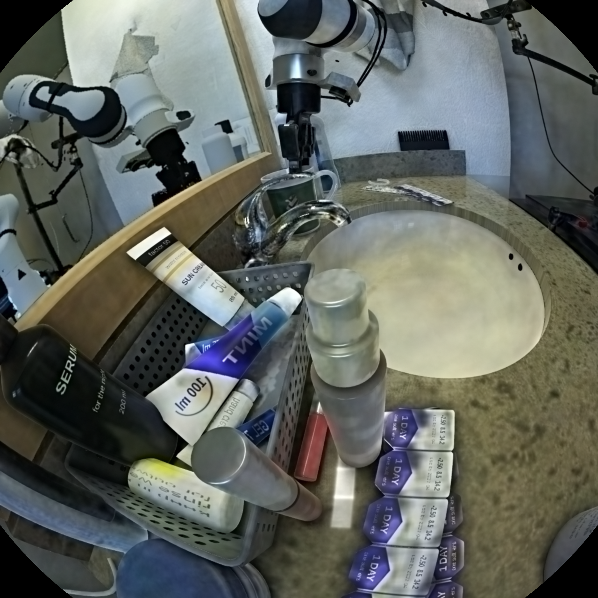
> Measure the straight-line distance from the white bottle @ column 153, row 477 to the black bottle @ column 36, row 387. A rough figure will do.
Approximately 0.09 m
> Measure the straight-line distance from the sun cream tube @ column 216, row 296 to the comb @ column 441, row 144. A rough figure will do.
Approximately 0.72 m
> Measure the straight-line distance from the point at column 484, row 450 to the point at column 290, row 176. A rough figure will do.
Approximately 0.32 m
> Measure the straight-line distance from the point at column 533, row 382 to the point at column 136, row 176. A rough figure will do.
Approximately 0.41 m
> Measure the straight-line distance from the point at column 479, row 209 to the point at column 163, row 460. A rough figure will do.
Approximately 0.58 m
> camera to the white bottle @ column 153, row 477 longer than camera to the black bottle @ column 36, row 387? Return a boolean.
True
